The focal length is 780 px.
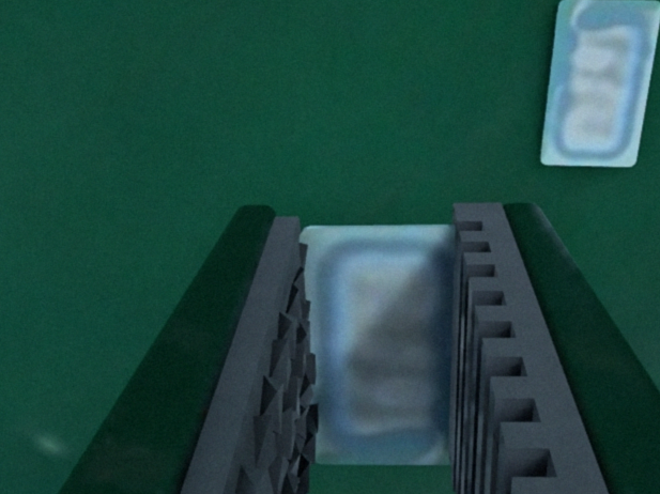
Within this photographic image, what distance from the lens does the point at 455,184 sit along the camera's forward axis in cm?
12.4

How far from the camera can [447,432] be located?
7.3 centimetres

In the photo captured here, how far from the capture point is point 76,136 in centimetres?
12.4

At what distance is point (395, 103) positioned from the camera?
119 millimetres

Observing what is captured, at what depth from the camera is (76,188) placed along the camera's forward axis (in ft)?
0.42

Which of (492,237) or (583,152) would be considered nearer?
(492,237)

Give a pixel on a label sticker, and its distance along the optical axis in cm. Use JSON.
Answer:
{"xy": [607, 101], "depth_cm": 11.5}

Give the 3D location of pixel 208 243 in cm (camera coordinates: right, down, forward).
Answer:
(-2.0, -0.1, 13.1)

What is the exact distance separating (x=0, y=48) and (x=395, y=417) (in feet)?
0.28

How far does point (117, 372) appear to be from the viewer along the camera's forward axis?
142mm

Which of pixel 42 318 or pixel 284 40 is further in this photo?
pixel 42 318

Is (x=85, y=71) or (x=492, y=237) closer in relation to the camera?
(x=492, y=237)

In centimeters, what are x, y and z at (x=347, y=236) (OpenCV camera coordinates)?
(0.1, -0.1, 6.5)

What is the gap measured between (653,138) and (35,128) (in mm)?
96

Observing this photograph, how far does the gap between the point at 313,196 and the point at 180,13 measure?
0.03m

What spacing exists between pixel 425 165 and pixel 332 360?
6.0cm

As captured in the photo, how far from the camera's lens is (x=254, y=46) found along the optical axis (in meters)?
0.12

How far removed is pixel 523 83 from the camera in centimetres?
11.7
